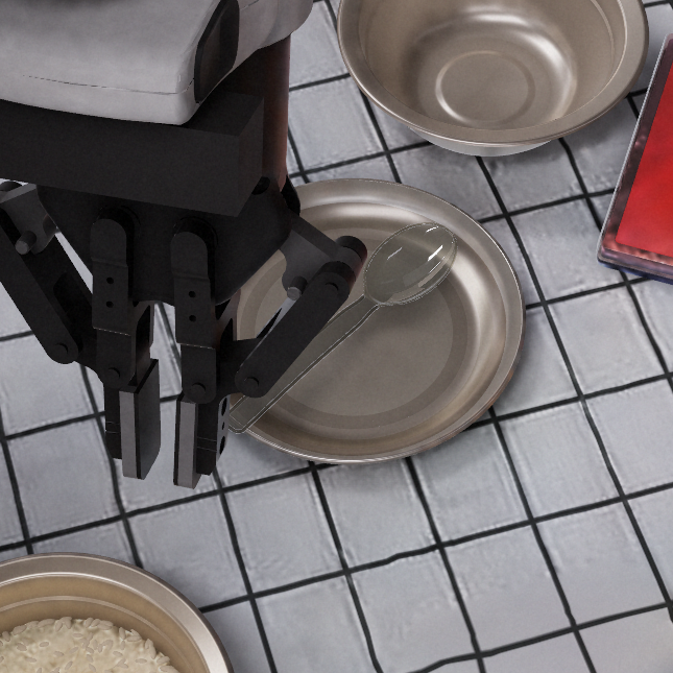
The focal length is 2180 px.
1. What's the depth of the metal bowl @ (7, 602) in this frame?
Maybe 0.800 metres.
2. which one closer to camera, point (153, 290) or point (168, 68)?
That would be point (168, 68).
3. Check whether the distance from the camera to point (144, 626) exceeds 1 metre.
no
4. Where along the depth axis is point (16, 11), counting from the camera?
Roughly 0.587 metres.
5. how far away is point (431, 388) from the camera in this shot
That's 0.887 metres.
